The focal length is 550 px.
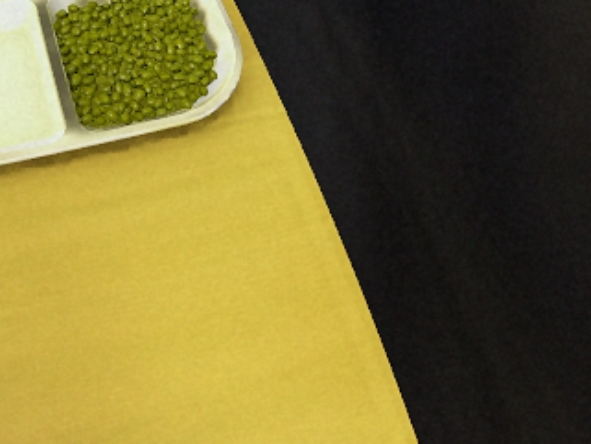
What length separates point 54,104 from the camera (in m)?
0.198

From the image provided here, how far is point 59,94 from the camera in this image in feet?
0.630

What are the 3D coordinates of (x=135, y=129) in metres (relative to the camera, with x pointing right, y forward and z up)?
(-0.060, 0.199, 0.035)

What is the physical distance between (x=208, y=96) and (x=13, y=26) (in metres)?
0.096

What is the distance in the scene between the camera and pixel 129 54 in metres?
0.223

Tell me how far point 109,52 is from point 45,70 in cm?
2.9

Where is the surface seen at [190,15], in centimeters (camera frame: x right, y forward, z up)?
(-4.8, 24.1, 9.7)

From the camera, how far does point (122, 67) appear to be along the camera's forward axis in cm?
22.0

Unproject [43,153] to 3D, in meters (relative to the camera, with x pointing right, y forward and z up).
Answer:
(-0.091, 0.182, 0.024)

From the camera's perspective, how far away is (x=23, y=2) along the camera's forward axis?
0.663 ft

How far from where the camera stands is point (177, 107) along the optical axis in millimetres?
222

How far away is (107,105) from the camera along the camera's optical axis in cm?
20.9

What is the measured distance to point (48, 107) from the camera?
0.205 metres

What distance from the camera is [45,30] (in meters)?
0.200
